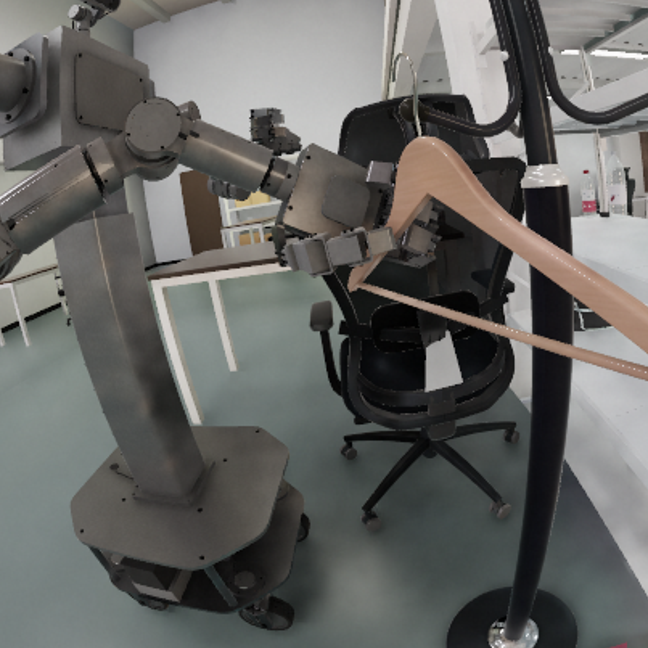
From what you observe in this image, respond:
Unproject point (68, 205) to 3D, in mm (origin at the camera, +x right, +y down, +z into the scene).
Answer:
(-260, -105, 322)

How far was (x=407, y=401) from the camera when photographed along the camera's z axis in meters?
0.93

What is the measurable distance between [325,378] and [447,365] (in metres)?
1.36

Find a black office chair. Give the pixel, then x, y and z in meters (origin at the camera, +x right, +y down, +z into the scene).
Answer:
[418, 346], at (0.234, 0.059, 0.952)

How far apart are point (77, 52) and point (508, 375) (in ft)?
3.98

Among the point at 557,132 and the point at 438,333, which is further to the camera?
the point at 557,132

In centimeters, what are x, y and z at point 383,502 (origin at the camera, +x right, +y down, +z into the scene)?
(18.5, 61.6, 123.6)

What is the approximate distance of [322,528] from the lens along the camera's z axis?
3.846ft

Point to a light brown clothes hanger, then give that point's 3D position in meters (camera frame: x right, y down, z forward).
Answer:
[431, 161], at (0.079, -0.119, 0.261)

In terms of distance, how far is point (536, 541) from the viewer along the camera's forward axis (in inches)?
18.46

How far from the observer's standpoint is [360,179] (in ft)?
1.35

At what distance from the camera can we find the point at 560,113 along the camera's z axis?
808 mm

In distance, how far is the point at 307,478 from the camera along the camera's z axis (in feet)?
4.69

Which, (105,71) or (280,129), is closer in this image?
(105,71)

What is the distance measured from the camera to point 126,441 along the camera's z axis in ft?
2.55

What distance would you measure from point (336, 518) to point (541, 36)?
1336 millimetres

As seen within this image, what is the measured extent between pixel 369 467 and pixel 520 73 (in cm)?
139.5

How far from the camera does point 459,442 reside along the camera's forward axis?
1.44 metres
